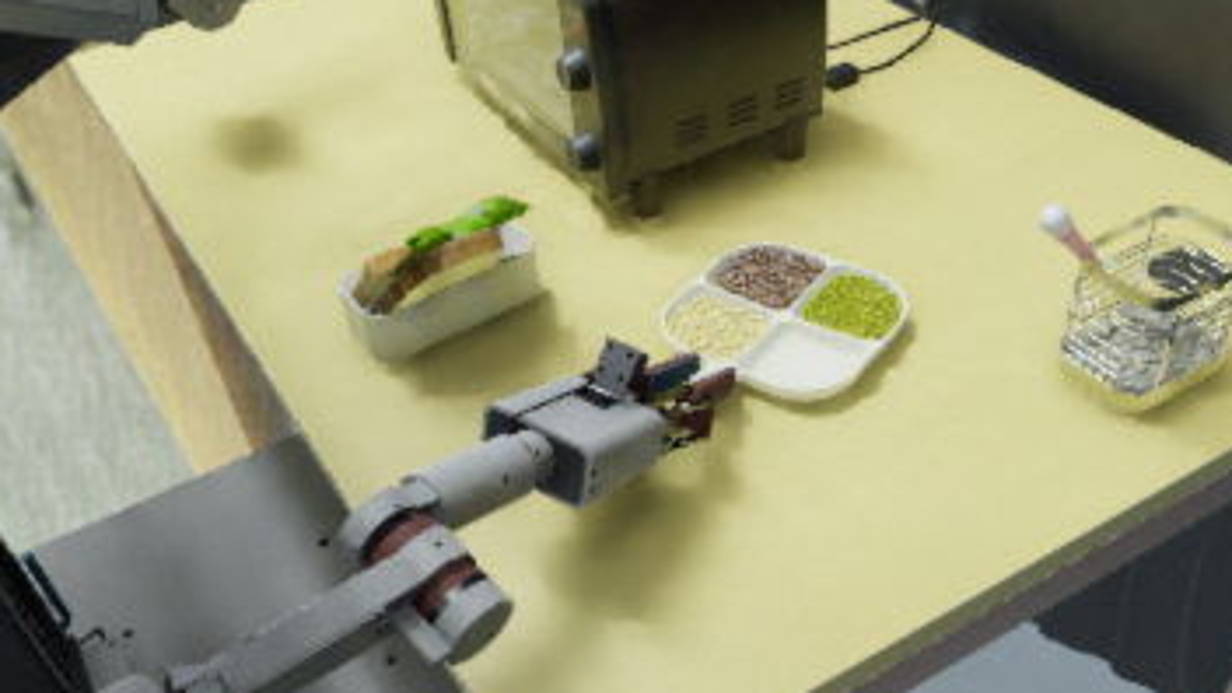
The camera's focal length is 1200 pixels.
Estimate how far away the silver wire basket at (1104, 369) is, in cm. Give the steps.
Real size ≈ 15.1 cm
Opposite edges: (1117, 408), (1189, 206)
Size in pixels = sqrt((1189 - 1117)^2 + (408 - 206)^2) = 214 px
Distance from the camera = focal length * real size / size in pixels = 1200 * 15.1 / 214 = 84.7 cm
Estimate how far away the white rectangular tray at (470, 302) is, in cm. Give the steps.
Real size ≈ 16.3 cm
Opposite edges: (347, 323), (538, 266)
Size in pixels = sqrt((538 - 347)^2 + (323 - 266)^2) = 199 px
Distance from the camera = focal length * real size / size in pixels = 1200 * 16.3 / 199 = 98.3 cm
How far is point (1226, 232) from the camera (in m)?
0.82
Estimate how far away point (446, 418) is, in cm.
91.6
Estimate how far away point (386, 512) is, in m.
0.62
